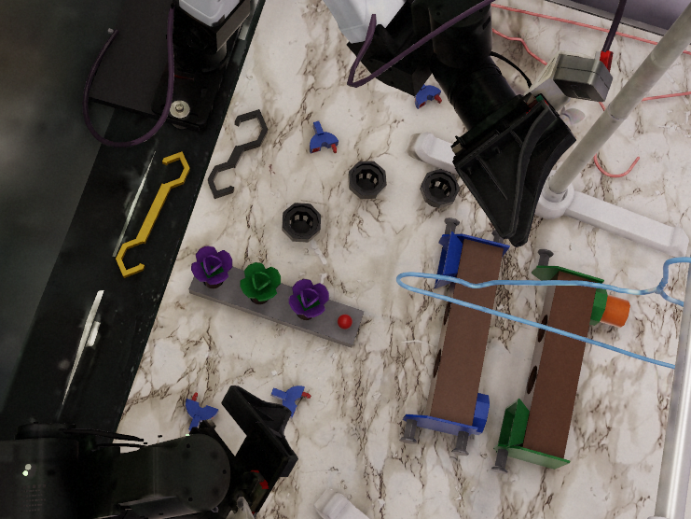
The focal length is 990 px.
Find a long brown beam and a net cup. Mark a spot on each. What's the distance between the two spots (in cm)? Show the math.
Long brown beam: pixel (465, 357), depth ≈ 115.7 cm
Net cup: pixel (295, 234), depth ≈ 119.0 cm
Difference across the image ≈ 24.9 cm
Depth difference = 119.0 - 115.7 = 3.3 cm
Total distance = √(difference across the image² + depth difference²) = √(24.9² + 3.3²) = 25.1 cm
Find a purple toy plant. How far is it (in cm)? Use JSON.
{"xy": [206, 269], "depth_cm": 111.9}
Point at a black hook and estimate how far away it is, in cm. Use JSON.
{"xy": [226, 190], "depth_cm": 122.0}
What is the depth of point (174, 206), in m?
1.212
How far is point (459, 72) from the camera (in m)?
0.946
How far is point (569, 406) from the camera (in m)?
1.159
